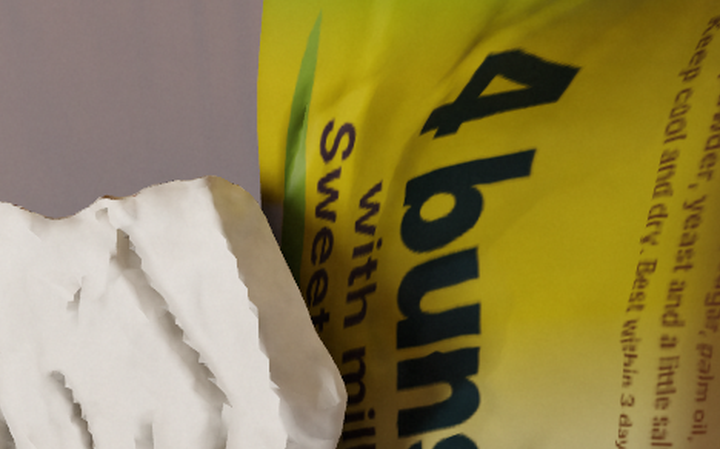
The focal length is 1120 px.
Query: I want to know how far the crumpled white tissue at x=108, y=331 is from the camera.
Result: 67 mm
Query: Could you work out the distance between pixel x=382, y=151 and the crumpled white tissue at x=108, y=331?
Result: 22 mm
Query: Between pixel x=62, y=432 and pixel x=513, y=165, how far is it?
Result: 36 mm
